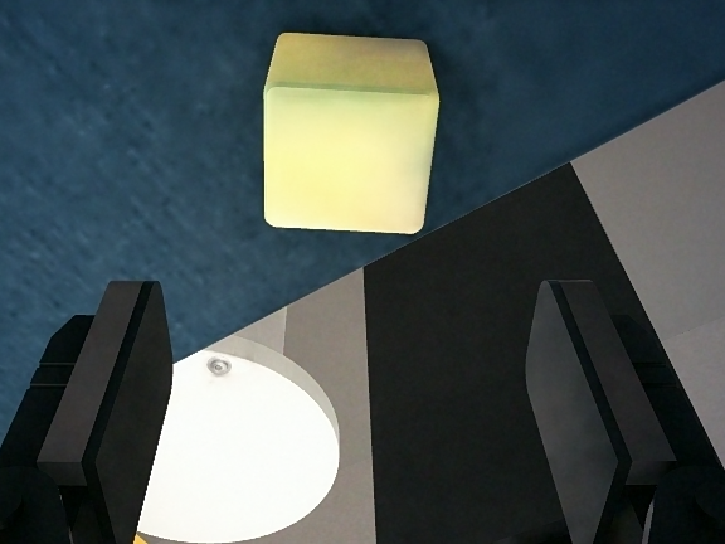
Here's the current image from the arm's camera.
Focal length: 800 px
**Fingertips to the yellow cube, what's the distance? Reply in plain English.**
The yellow cube is located 2.2 inches from the end effector's fingertips.

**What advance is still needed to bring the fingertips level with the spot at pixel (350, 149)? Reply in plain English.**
Counting only the direction the gripper points, the spot at pixel (350, 149) is ahead of the jaw tips by 2.2 inches.

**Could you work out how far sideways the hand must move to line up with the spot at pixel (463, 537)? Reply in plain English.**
In the left-right direction, the spot at pixel (463, 537) is displaced from the claw by 2.0 inches right.

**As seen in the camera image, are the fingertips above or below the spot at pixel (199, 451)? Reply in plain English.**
The fingertips appear above the spot at pixel (199, 451) in the camera image.

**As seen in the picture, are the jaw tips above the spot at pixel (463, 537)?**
Yes.

